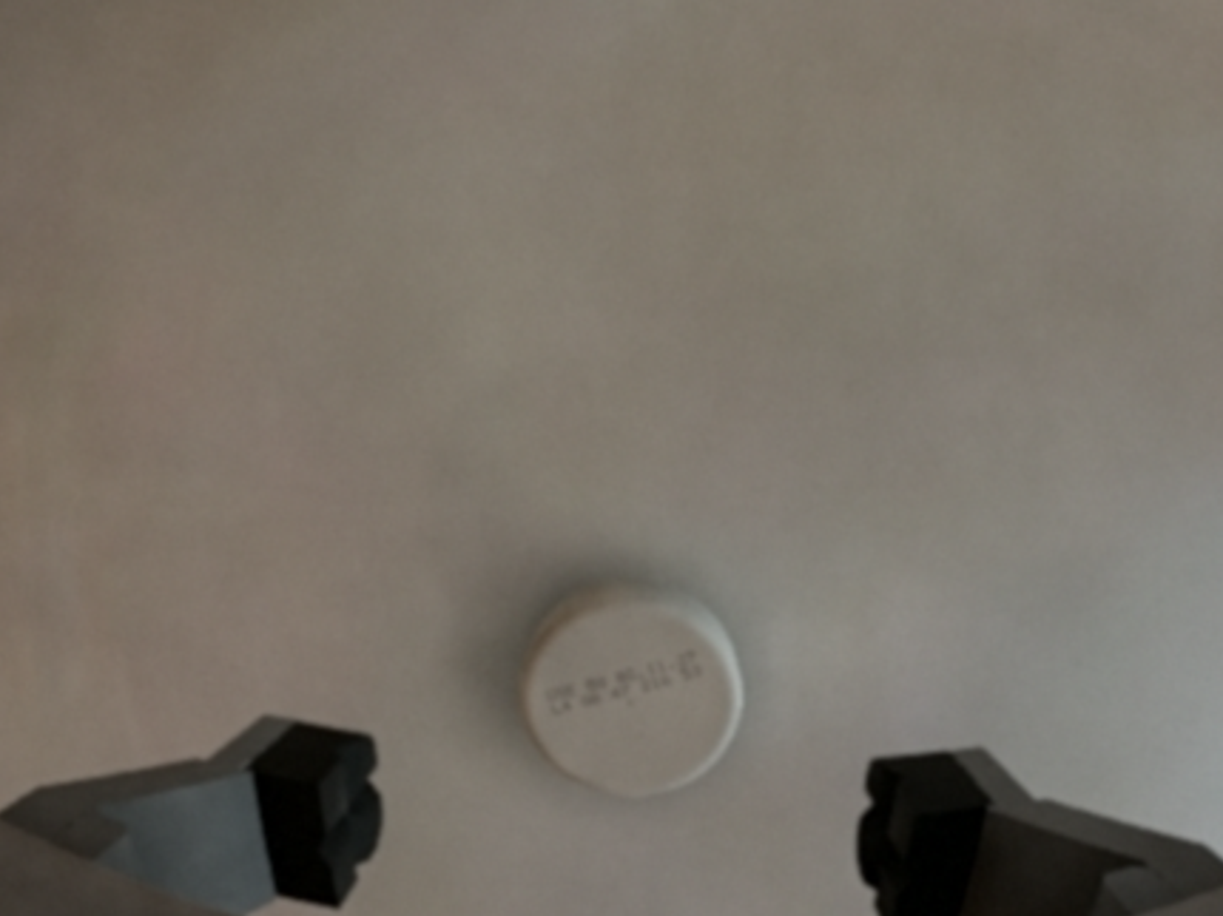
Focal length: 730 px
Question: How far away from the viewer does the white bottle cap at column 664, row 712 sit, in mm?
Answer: Estimated at 116 mm.

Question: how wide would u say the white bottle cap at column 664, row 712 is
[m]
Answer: It's about 0.037 m across.

